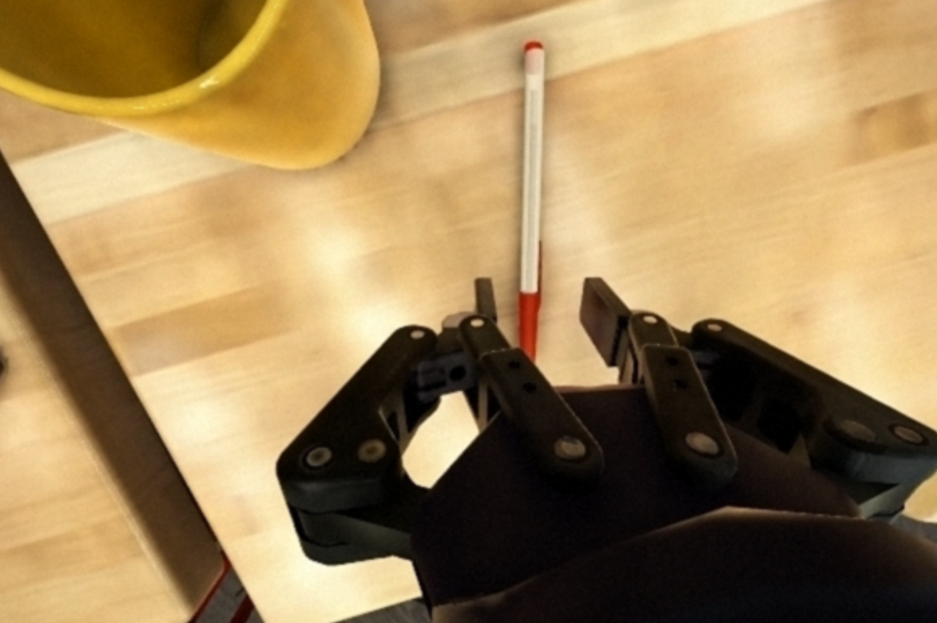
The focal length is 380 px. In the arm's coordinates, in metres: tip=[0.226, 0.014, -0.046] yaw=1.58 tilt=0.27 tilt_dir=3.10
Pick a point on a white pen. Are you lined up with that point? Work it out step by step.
White pen: at (535, 67)
Going straight down, the gripper lands at: (528, 291)
Offset right in the image: about 0.002 m
Offset up in the image: about 0.097 m
Image right, in the arm's axes = (cos(yaw), sin(yaw)) = (cos(1.58), sin(1.58)) = (-0.009, 1.000)
Image up, in the arm's axes = (-sin(yaw), cos(yaw)) = (-1.000, -0.009)
Move = offset right * image right + offset up * image up = 0.002 * (-0.009, 1.000) + 0.097 * (-1.000, -0.009) = (-0.097, 0.001) m
Goal = tip + move = (0.226, 0.014) + (-0.097, 0.001) = (0.129, 0.015) m
Distance to move = sqrt((-0.097)^2 + 0.001^2) = 0.097 m
Lined up (within 0.02 m)? 0.097 >= 0.02, so no
